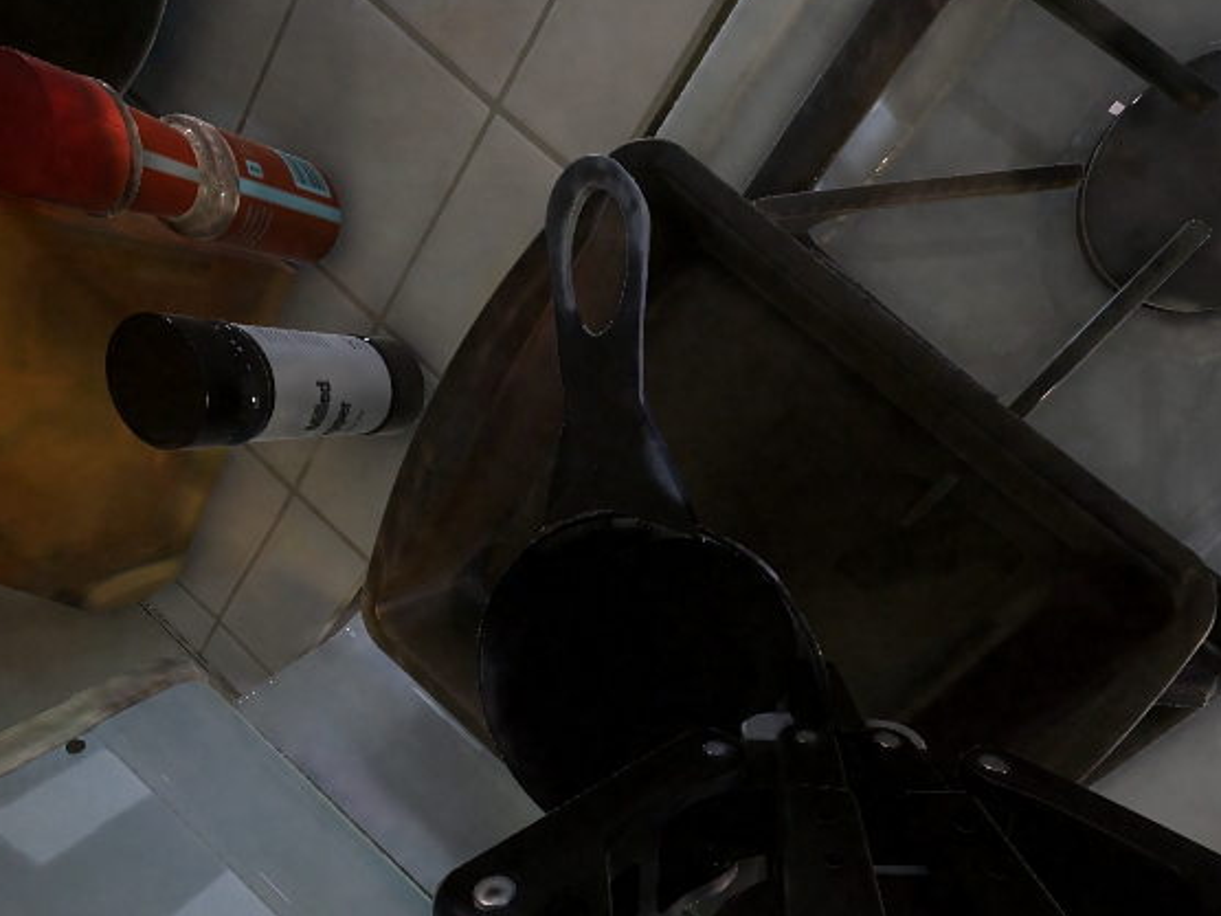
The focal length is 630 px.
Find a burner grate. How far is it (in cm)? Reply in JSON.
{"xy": [839, 91], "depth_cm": 22.7}
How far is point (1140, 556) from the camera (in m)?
0.172
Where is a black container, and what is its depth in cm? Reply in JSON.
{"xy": [710, 618], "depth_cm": 19.7}
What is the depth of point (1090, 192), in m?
0.224
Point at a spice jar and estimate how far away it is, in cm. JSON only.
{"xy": [227, 196], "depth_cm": 24.7}
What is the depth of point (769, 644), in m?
0.192
